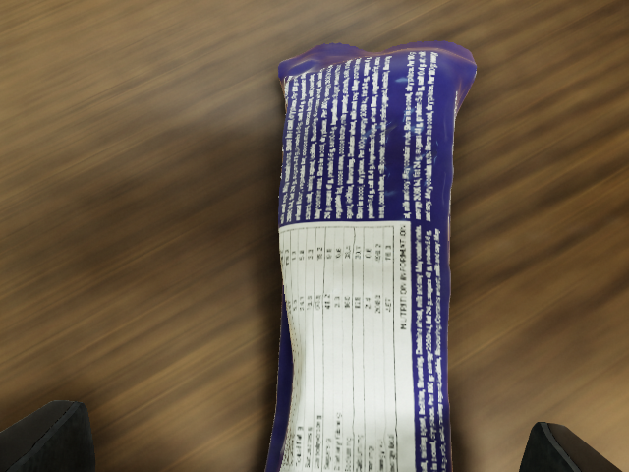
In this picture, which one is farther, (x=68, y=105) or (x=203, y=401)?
(x=68, y=105)

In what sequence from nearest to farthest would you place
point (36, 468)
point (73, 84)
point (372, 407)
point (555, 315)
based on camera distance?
point (36, 468) → point (372, 407) → point (555, 315) → point (73, 84)

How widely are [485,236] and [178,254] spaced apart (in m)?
0.058

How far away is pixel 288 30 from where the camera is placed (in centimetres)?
14.8

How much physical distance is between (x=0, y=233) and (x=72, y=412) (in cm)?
5.5

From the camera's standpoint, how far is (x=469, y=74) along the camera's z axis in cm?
12.5

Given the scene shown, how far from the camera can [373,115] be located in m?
0.117

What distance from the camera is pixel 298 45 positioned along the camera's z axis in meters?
0.146

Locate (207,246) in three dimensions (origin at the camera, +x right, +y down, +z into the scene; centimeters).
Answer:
(-2.0, 0.2, 12.7)

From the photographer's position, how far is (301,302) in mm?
106

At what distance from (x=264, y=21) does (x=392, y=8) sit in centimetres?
2.9

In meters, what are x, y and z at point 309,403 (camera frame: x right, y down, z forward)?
(-0.001, 0.025, 0.099)

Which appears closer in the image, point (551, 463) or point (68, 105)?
point (551, 463)

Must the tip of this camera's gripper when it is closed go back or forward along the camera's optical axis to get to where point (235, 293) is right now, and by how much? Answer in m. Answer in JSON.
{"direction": "forward", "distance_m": 0.027}

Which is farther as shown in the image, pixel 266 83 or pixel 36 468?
pixel 266 83

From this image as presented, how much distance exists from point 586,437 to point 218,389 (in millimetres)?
63

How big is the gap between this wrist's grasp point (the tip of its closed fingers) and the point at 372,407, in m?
0.011

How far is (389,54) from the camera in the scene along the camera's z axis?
0.124m

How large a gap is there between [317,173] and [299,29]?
48 millimetres

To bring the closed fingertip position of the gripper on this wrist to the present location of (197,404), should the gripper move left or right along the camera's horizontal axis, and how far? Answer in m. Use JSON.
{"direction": "left", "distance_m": 0.019}

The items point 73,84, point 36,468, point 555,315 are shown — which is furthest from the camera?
point 73,84

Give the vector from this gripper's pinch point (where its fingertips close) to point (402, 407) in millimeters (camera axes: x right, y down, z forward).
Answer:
(14, -5, 0)

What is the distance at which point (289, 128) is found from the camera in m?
0.121

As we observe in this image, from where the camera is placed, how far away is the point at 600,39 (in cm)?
14.7

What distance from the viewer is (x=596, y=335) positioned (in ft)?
0.396

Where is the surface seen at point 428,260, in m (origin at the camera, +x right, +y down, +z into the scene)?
(0.018, 0.004, 0.105)
